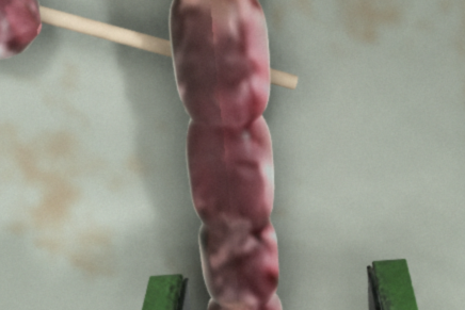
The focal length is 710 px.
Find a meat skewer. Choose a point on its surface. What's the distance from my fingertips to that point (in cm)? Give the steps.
Where the fingertips would meet: at (280, 304), depth ~ 16.0 cm
Meat skewer: at (221, 39), depth ~ 16.8 cm
Ahead = object depth - fingertip depth = 16.8 - 16.0 = 0.8 cm
Right of the fingertips ~ -1.5 cm
Down from the fingertips ~ -6.1 cm
Straight-line distance = sqrt(ahead**2 + right**2 + down**2) = sqrt(0.8**2 + (-1.5)**2 + (-6.1)**2) = 6.3 cm
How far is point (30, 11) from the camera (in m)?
0.17
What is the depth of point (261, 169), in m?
0.19
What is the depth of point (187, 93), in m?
0.18
